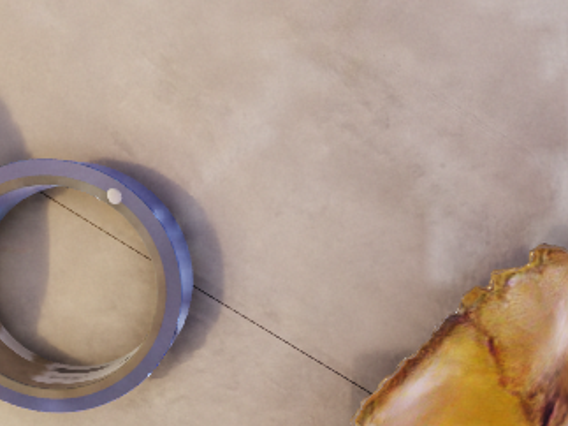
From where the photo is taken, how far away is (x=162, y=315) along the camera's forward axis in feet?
0.607

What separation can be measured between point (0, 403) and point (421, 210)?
19.4 cm

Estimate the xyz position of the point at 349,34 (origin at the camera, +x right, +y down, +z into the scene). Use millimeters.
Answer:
(25, -69, 204)

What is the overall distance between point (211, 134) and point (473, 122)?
10.5 centimetres

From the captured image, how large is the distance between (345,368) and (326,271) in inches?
1.68

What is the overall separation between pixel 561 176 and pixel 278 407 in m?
0.151

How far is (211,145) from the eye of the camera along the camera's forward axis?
206mm

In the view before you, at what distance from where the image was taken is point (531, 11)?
204 millimetres

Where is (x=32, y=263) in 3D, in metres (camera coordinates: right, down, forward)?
(-0.103, 0.021, 0.208)

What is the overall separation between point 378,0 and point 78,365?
0.626 feet

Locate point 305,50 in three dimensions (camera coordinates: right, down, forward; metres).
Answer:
(0.008, -0.063, 0.204)

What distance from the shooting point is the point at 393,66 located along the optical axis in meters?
0.205

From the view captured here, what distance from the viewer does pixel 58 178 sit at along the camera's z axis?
18.1 centimetres

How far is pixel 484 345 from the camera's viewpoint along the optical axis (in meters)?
0.165

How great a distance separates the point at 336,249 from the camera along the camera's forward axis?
210 millimetres

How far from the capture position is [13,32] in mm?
202

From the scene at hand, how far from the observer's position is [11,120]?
0.204 meters
